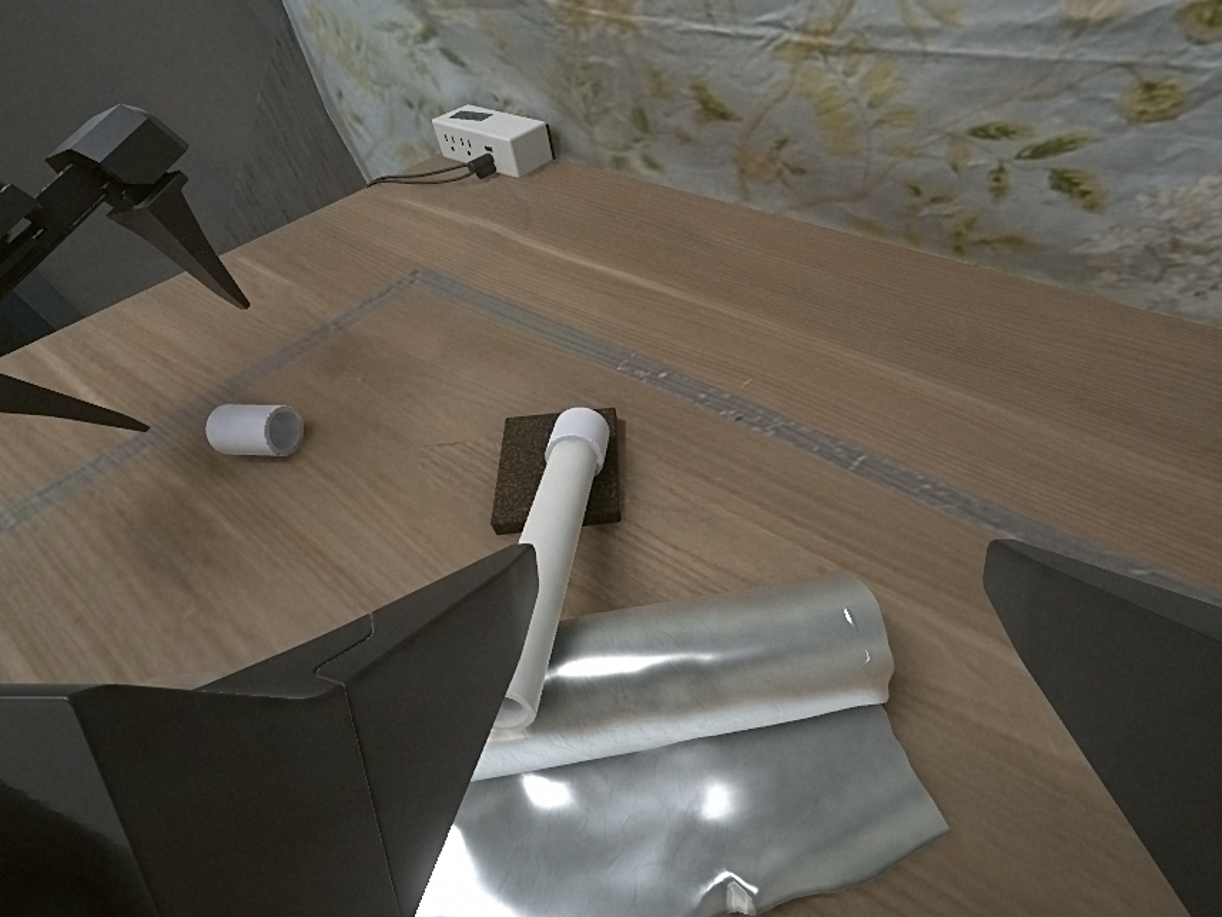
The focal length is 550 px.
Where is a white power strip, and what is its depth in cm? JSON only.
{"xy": [522, 146], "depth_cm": 63.7}
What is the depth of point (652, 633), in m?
0.231
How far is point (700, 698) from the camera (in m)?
0.223
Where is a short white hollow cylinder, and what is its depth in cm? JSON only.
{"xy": [226, 422], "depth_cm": 35.5}
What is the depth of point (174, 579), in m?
0.318
